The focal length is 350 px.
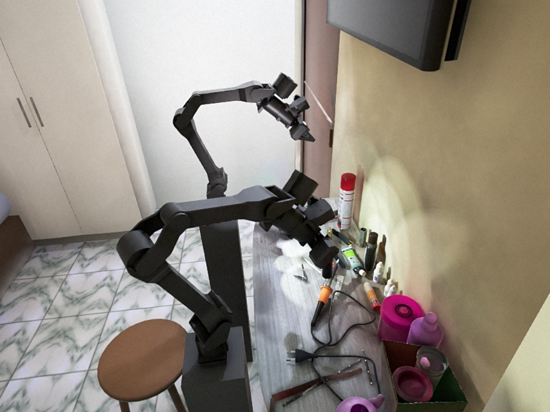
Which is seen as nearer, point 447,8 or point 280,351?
point 447,8

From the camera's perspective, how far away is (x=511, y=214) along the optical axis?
0.495m

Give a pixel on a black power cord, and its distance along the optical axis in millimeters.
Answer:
[302,354], 805 millimeters

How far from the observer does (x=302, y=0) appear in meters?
2.022

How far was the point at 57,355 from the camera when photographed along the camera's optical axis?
186.8cm

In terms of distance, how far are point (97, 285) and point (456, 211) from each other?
7.455 ft

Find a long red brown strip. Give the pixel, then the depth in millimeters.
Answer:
(283, 395), 741 millimeters

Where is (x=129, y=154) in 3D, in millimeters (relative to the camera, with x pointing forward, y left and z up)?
(2372, 975, 348)

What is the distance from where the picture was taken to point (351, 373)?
77.7 centimetres

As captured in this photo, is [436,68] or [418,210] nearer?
[436,68]

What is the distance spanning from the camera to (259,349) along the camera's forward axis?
0.839m

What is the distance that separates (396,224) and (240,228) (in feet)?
6.359

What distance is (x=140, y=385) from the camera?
1.176 meters

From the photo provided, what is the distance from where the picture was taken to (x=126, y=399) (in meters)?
1.144

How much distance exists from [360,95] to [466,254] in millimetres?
678

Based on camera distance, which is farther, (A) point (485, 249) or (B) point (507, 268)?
(A) point (485, 249)

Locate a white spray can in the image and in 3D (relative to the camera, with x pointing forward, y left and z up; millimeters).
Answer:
(342, 219), at (1197, -234, -45)

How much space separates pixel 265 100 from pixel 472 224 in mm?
755

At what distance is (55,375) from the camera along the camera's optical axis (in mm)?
1773

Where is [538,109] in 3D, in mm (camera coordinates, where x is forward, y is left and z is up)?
(434, -334, 122)
